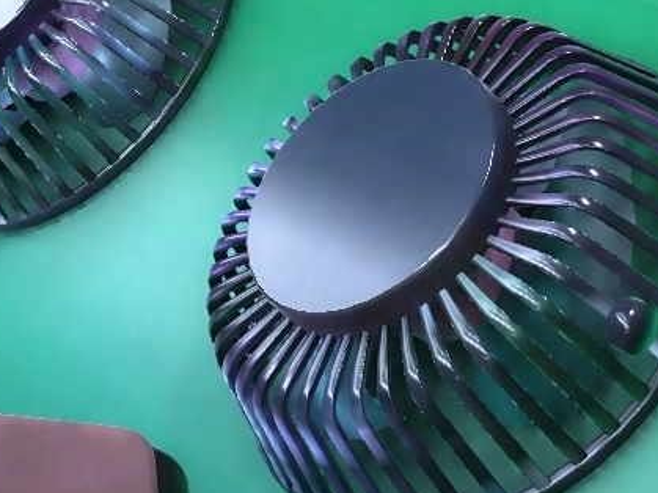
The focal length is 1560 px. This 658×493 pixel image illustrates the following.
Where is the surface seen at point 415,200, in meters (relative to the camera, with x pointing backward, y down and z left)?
(-0.363, -0.011, -0.020)

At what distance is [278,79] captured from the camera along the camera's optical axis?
51.4cm

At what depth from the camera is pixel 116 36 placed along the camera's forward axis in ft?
1.832

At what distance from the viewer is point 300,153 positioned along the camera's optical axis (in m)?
0.400

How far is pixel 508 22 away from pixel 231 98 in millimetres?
152

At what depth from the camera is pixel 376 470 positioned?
39.8cm

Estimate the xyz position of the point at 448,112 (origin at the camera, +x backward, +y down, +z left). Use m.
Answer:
(-0.373, -0.032, -0.029)

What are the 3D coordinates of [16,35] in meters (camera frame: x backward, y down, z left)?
(-0.537, -0.071, 0.104)

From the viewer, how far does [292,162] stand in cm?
39.9

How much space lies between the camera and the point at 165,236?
1.660ft

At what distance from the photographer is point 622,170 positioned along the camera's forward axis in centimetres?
36.6

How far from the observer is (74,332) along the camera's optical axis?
50.9cm

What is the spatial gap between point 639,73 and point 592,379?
8.7 cm

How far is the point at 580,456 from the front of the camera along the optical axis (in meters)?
0.352
